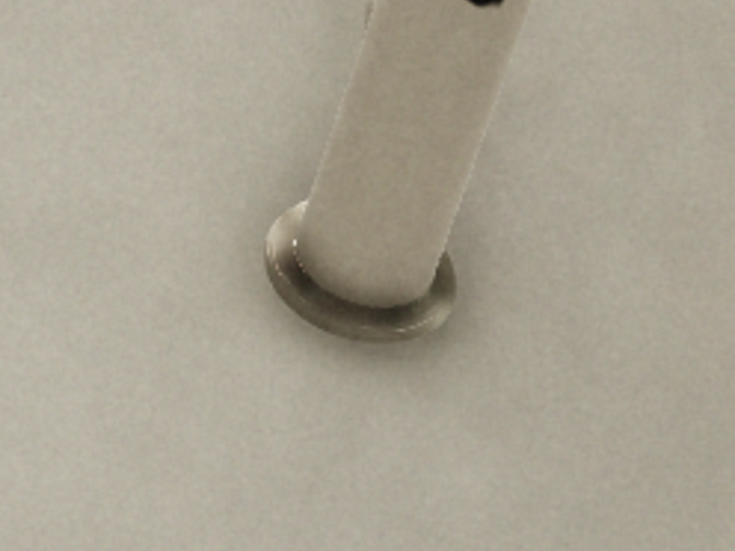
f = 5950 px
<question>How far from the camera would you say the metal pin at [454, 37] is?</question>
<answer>about 54 centimetres</answer>
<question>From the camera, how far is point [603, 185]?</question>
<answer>about 59 centimetres</answer>
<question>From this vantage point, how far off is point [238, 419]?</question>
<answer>about 55 centimetres</answer>
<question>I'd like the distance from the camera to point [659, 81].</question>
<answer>about 61 centimetres</answer>
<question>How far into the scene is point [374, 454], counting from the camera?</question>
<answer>about 55 centimetres</answer>
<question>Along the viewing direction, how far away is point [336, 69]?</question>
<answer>about 59 centimetres</answer>
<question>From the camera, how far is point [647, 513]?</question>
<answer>about 56 centimetres</answer>
